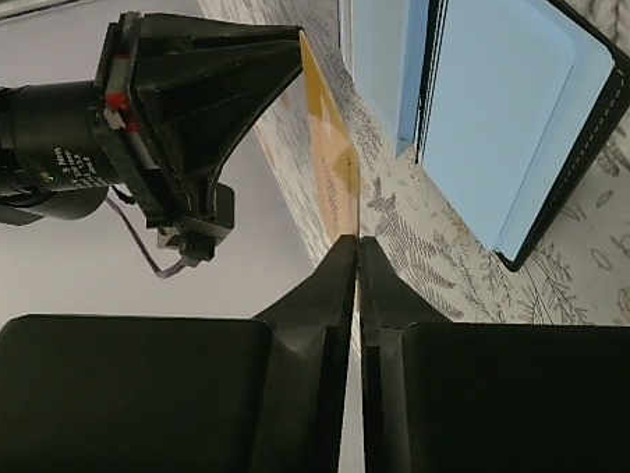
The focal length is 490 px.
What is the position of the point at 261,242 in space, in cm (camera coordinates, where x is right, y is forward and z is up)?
(-7.4, 71.2, -0.8)

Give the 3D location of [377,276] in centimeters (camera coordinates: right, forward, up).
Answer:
(1.4, 10.7, -0.9)

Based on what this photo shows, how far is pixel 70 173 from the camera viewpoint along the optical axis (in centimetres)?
27.0

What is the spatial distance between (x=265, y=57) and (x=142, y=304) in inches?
20.34

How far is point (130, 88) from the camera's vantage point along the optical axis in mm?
229

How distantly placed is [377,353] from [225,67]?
0.20 metres

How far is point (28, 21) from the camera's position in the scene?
2.294ft

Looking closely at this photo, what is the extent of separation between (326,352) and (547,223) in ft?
0.39

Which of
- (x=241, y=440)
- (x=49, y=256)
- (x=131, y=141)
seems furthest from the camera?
(x=49, y=256)

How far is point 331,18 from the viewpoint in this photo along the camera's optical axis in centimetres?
28.0

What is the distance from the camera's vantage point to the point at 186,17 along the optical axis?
25.5 cm

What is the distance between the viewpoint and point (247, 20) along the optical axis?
0.47 metres

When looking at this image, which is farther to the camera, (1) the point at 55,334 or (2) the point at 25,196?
(2) the point at 25,196

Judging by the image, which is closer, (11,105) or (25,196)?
(11,105)

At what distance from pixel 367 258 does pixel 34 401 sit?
0.09 m

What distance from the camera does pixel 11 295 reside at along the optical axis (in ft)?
2.16

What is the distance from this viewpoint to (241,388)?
0.113 feet
